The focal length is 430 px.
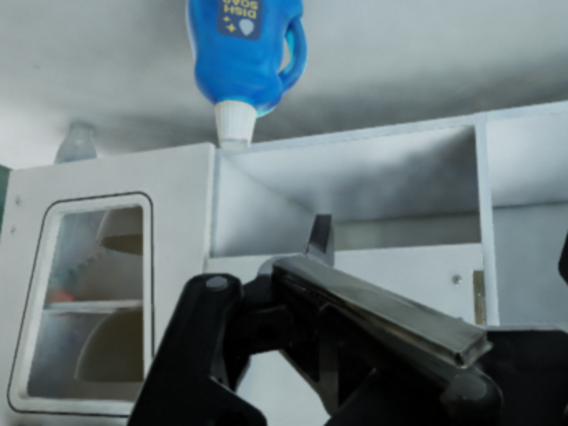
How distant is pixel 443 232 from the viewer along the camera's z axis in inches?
23.31

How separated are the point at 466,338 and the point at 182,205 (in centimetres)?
38.4

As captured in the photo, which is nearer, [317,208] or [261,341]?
[261,341]

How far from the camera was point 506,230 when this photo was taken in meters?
0.540

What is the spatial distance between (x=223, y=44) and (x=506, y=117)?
21.8 centimetres

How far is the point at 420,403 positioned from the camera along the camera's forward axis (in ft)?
0.232

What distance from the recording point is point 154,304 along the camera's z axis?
1.370ft

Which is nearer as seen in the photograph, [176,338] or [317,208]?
[176,338]

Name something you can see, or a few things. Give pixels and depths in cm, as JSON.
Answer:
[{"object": "blue detergent bottle", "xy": [261, 13], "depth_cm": 28.2}]

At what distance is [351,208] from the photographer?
23.38 inches

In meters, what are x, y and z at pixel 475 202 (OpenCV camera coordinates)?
(0.263, -0.013, 0.537)

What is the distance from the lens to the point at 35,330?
0.482 metres

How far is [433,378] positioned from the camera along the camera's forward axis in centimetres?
6.9

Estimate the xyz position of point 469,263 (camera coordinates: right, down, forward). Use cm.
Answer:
(14.2, 3.8, 29.8)

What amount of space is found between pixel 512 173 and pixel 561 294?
0.637 feet

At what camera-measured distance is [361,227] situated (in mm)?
654

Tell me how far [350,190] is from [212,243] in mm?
185
